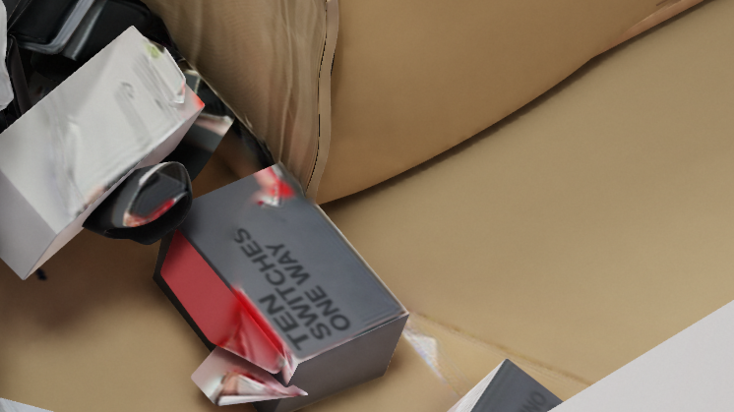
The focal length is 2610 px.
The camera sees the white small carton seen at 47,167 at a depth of 96.0 centimetres.
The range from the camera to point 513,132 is 114.1 centimetres.
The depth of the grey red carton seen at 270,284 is 100.3 centimetres.
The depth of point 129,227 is 99.1 centimetres.
